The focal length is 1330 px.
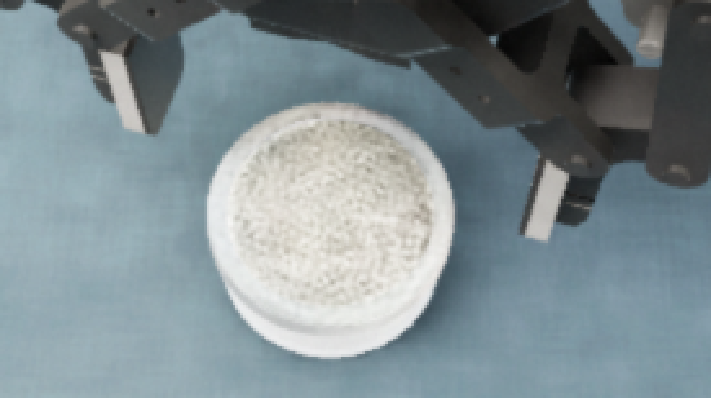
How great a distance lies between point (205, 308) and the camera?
356 mm

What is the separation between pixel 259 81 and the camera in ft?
1.267

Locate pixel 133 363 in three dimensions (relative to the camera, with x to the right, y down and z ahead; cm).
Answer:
(-5.8, 4.3, 34.9)

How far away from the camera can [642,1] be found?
8.56 inches

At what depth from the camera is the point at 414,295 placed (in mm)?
327

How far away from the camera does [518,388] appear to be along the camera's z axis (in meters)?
0.348

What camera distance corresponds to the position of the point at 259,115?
0.381 metres

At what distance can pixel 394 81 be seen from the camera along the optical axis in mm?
387

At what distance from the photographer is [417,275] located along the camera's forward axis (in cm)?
32.9

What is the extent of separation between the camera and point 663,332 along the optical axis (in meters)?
0.355
